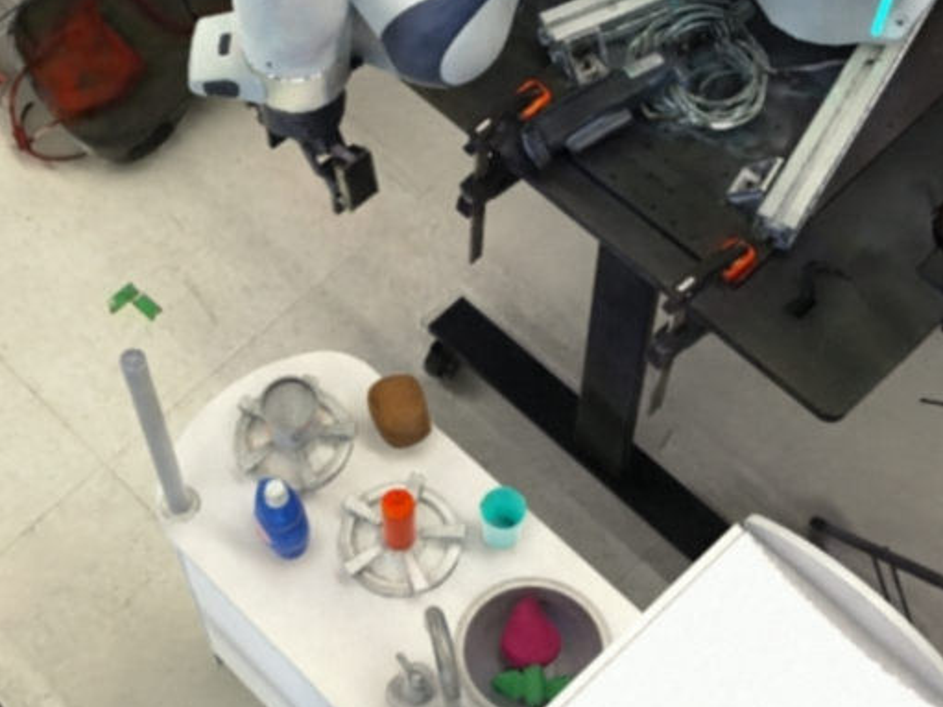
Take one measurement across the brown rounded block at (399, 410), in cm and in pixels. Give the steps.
Actual span ≈ 8.0 cm
Edges: (385, 376), (413, 444)
Span in pixels = √((413 - 385)² + (444 - 376)²) = 74 px
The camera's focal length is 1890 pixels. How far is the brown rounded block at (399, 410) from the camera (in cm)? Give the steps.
Distance from the camera = focal length · actual span / span in pixels = 1890 · 8.0 / 74 = 204.3 cm
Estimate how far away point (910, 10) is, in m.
1.847
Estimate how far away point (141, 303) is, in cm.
273.0
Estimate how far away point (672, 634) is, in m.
1.571
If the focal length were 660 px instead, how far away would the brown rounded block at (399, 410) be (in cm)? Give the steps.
Distance from the camera = focal length · actual span / span in pixels = 660 · 8.0 / 74 = 71.4 cm
